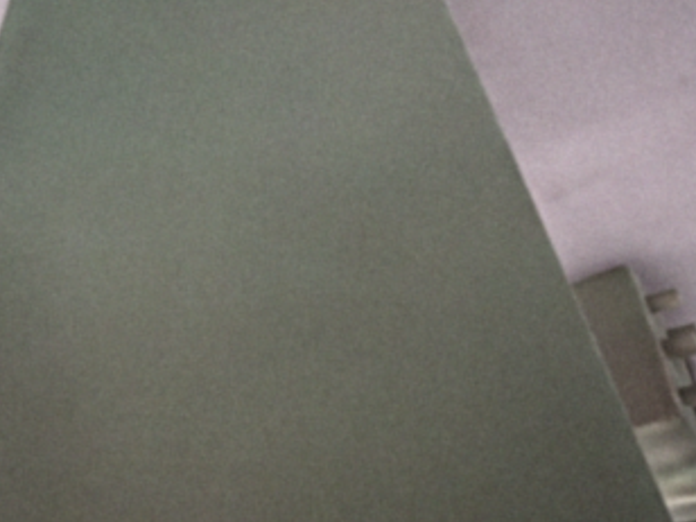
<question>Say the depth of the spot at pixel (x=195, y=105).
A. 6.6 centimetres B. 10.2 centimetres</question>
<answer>B</answer>
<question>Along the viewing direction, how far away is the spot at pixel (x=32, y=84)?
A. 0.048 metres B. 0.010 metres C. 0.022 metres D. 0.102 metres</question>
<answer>D</answer>
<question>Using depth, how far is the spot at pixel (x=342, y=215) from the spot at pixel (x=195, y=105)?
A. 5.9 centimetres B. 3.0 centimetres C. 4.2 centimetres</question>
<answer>B</answer>
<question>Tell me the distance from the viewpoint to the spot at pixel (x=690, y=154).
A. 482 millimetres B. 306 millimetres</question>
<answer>B</answer>
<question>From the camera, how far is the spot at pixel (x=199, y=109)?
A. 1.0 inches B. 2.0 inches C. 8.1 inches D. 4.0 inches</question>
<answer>D</answer>
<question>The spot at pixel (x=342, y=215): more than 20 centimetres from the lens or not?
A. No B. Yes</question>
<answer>A</answer>
